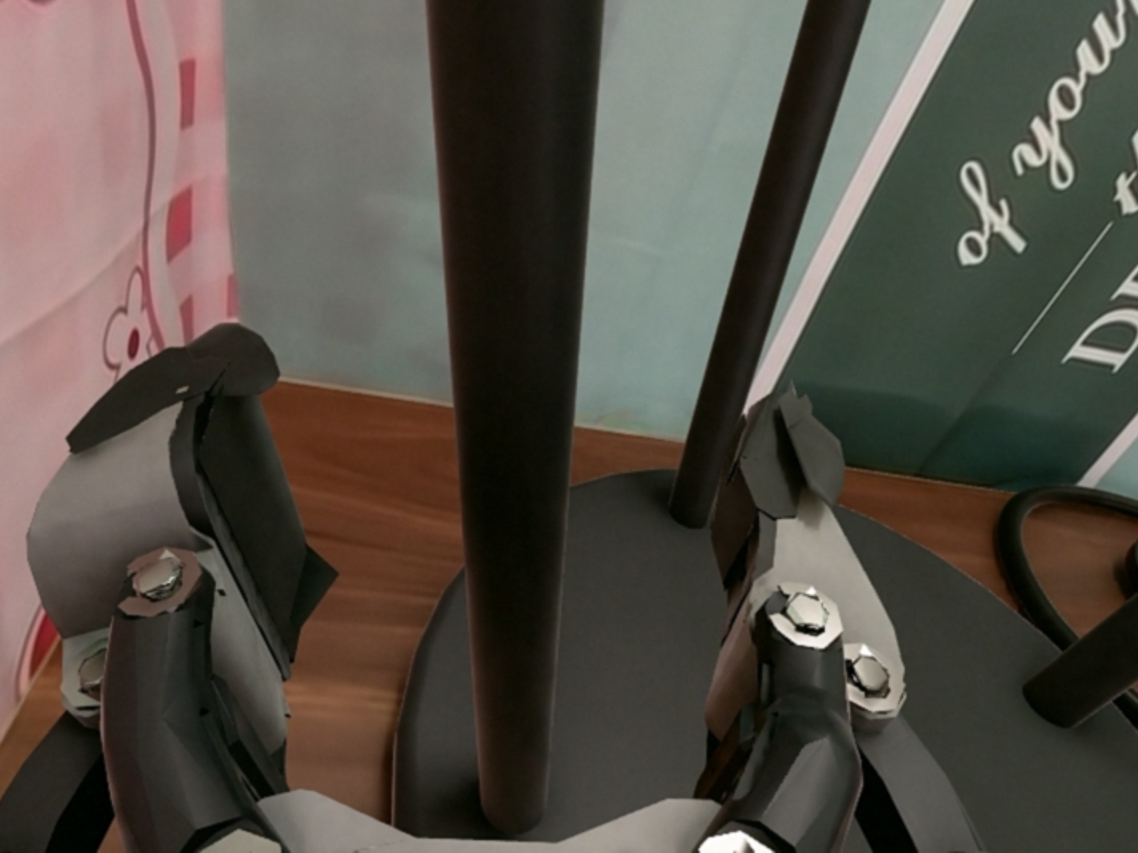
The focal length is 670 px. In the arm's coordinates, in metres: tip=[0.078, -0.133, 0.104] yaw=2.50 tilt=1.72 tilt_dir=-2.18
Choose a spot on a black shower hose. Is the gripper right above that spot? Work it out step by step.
Black shower hose: pixel (1062, 633)
Spot straight below the gripper: (477, 521)
Error right in the picture ≈ 0.364 m
Error up in the picture ≈ 0.130 m (measured parallel to the ground, though from here the point appears below the landing spot)
Picture right, in the arm's axes = (cos(yaw), sin(yaw)) = (cos(2.50), sin(2.50)) = (-0.801, 0.598)
Picture up, in the arm's axes = (-sin(yaw), cos(yaw)) = (-0.598, -0.801)
Move = error right × picture right + error up × picture up = 0.364 × (-0.801, 0.598) + 0.130 × (-0.598, -0.801) = (-0.369, 0.114) m
Goal = tip + move = (0.078, -0.133) + (-0.369, 0.114) = (-0.291, -0.019) m
Distance to move = √((-0.369)² + 0.114²) = 0.386 m
Lined up (within 0.02 m)? 0.386 ≥ 0.02, so no
